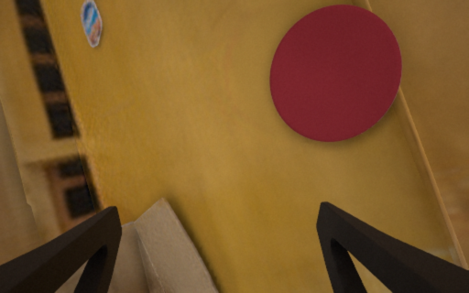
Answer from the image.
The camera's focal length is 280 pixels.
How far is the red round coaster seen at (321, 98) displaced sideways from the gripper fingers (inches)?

right by 2.8

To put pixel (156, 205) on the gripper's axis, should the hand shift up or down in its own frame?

down

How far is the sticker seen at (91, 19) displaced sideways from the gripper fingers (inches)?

left by 6.8

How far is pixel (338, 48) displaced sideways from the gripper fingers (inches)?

right by 3.1

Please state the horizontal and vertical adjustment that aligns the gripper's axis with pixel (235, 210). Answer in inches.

right by 0.5, then down by 3.9

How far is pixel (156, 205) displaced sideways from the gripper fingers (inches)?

left by 3.0

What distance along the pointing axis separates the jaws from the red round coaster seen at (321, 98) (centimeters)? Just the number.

9.3

